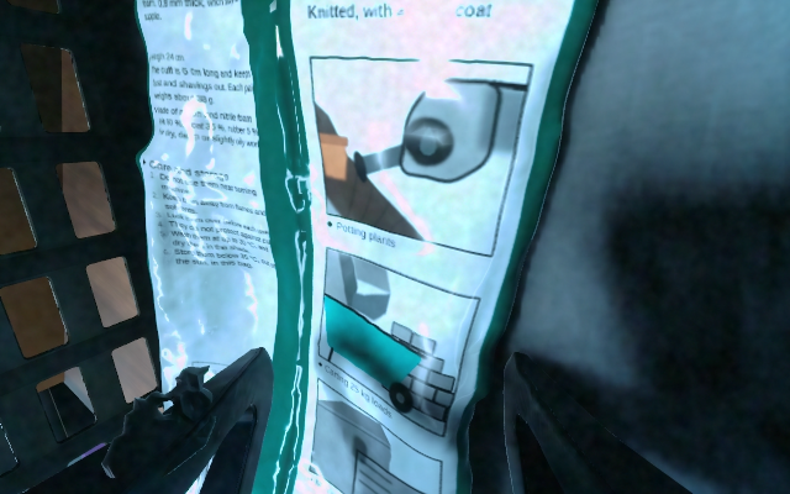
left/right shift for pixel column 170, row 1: left 6.2 cm
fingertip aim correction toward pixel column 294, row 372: left 3.4 cm, then down 2.1 cm
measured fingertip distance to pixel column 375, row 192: 5.0 cm
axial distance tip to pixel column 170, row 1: 4.6 cm
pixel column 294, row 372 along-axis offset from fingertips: 1.8 cm
